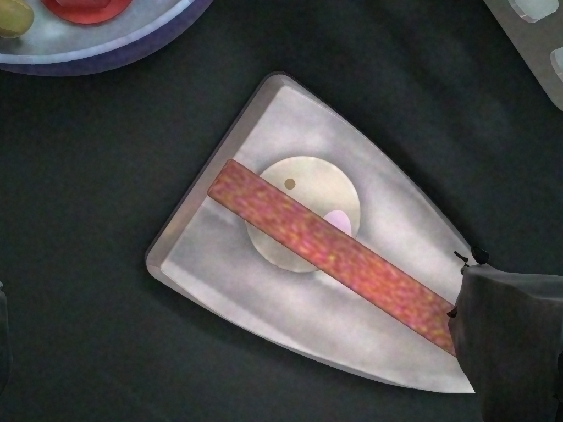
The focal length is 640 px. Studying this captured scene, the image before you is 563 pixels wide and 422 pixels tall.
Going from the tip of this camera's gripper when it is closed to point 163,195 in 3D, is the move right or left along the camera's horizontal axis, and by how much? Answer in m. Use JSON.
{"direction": "left", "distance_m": 0.033}

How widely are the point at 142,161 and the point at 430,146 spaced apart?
0.098 meters

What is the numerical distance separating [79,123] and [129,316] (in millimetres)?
66

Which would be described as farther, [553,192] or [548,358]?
[553,192]

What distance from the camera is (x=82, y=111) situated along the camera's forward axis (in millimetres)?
212

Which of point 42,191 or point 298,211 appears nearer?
point 298,211

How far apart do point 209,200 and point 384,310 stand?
2.68 inches

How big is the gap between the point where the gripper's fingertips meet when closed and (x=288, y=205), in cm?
5.9

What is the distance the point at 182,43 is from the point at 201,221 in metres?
0.064

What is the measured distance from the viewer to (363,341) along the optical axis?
195 mm

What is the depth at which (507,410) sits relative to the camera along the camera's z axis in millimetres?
71

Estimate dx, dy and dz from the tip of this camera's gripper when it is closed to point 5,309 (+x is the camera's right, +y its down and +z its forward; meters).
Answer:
(-0.029, 0.001, -0.004)

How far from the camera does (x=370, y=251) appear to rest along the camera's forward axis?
0.479 ft

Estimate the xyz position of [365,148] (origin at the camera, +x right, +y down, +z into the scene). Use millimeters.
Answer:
(25, -19, 194)

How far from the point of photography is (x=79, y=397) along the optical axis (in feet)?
0.703

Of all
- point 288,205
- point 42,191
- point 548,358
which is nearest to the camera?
point 548,358

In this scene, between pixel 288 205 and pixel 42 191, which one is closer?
pixel 288 205

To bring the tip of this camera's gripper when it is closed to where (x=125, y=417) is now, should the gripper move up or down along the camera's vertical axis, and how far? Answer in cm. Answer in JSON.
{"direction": "down", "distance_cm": 5.8}

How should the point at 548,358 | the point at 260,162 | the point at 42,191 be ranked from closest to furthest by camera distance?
the point at 548,358 → the point at 260,162 → the point at 42,191

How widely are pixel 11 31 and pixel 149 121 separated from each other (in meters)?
0.051

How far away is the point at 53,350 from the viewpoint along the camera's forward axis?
213 millimetres

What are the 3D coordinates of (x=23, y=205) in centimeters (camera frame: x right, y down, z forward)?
(-8.5, -0.2, 21.2)

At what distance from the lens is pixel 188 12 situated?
165 millimetres

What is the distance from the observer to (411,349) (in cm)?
19.6

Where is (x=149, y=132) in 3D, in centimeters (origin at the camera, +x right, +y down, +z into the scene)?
(-4.4, -2.6, 21.4)

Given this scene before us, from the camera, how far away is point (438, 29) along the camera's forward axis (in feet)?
0.721

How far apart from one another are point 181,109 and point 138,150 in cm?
2.0
